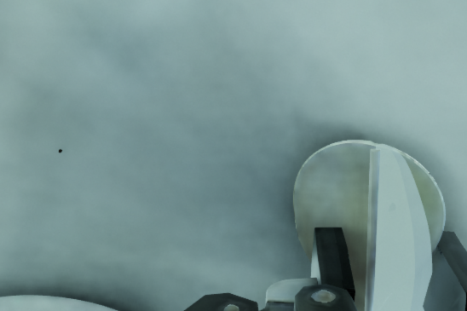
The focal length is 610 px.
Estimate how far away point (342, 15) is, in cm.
13.8
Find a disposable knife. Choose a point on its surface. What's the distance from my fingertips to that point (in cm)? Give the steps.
Where the fingertips would meet: at (379, 263), depth: about 17.0 cm
Disposable knife: at (407, 245), depth: about 15.2 cm
Forward = object depth - fingertip depth = 15.2 - 17.0 = -1.8 cm
Right of the fingertips: about 0.4 cm
Down from the fingertips: about -0.7 cm
Total distance = sqrt(forward^2 + right^2 + down^2) = sqrt((-1.8)^2 + 0.4^2 + (-0.7)^2) = 2.0 cm
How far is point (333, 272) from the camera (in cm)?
13.9
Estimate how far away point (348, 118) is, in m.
0.152
